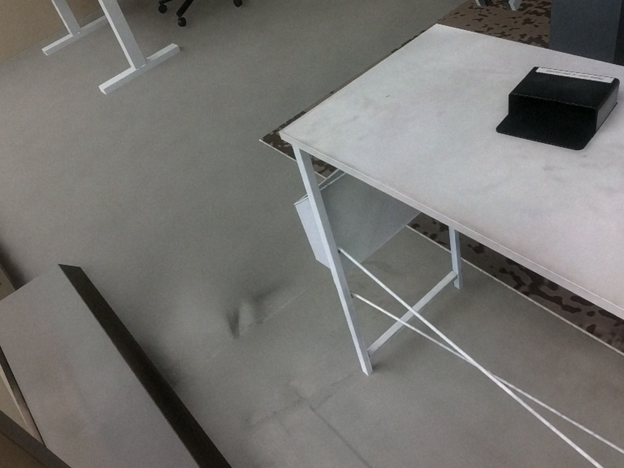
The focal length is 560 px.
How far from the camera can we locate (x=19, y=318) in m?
1.81

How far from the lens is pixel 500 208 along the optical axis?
714 millimetres

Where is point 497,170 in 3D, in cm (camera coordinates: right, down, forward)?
(24.8, -8.5, 76.4)

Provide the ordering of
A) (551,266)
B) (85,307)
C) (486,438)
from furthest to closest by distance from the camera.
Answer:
(85,307) > (486,438) > (551,266)

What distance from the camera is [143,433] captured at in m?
1.40

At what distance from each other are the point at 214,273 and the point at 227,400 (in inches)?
19.05

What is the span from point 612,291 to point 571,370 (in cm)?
84.6

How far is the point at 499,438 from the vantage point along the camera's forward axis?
1.27 metres

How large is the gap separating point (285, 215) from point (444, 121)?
3.768 ft

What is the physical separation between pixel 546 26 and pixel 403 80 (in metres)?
1.79

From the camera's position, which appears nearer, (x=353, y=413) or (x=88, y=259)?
(x=353, y=413)

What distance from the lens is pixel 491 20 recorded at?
2.58 metres

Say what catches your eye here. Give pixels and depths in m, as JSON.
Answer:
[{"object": "black container", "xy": [547, 120], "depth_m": 0.808}]

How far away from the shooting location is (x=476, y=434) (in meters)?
1.29

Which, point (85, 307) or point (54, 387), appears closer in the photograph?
point (54, 387)

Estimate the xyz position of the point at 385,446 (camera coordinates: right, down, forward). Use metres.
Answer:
(0.170, 0.493, 1.314)

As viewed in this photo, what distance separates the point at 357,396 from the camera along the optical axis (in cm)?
142.1

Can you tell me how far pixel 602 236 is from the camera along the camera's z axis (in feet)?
2.12
